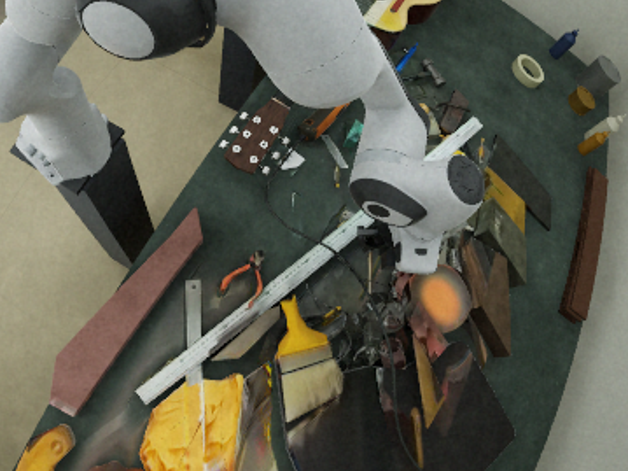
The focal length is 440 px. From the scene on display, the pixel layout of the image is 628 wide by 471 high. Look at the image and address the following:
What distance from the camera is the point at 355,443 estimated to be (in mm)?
727

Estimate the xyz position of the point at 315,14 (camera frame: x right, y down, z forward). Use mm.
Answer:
(5, -178, 325)

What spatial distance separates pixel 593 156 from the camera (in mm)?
1184

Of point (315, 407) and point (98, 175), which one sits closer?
point (315, 407)

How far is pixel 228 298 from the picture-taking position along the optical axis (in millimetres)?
795

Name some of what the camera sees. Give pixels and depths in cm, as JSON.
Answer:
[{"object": "yellow handled paint brush", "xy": [308, 394], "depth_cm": 71.7}, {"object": "yellow-orange cloth", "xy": [175, 436], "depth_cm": 68.2}, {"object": "long reddish board", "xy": [133, 295], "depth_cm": 72.8}, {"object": "long metal ruler", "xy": [261, 307], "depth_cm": 78.8}]

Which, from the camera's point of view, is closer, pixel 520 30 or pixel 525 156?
pixel 525 156

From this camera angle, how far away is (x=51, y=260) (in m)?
1.462

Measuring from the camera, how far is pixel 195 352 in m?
0.734

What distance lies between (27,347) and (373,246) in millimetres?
1371

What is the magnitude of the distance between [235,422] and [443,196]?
0.510 metres

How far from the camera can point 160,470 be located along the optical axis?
657mm

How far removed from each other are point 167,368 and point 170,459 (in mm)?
166

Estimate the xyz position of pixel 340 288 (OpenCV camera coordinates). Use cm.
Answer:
(5.2, 10.2, 85.4)

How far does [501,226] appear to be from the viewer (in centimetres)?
91.9

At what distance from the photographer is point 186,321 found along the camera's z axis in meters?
0.757

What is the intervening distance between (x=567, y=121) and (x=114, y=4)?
4.392ft

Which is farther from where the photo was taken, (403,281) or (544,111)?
(544,111)
